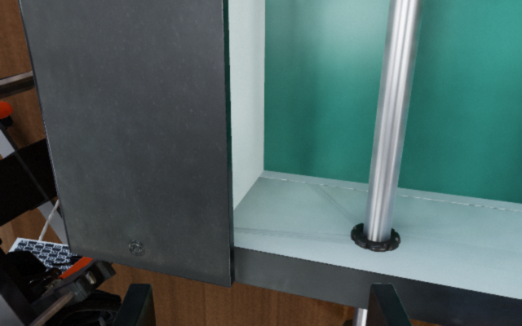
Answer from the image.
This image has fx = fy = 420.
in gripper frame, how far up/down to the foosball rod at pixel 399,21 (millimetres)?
up 91 mm
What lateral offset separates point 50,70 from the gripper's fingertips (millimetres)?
left 114 mm
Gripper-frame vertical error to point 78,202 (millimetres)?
down 16 mm
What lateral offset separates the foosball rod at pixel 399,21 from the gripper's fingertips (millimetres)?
right 65 mm
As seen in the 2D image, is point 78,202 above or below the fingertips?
above
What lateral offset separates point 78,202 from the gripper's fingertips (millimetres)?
left 112 mm
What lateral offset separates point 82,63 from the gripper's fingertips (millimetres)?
left 94 mm
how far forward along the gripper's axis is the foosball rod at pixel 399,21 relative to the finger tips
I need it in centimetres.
8.1 cm
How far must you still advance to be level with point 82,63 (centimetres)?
9.6 cm
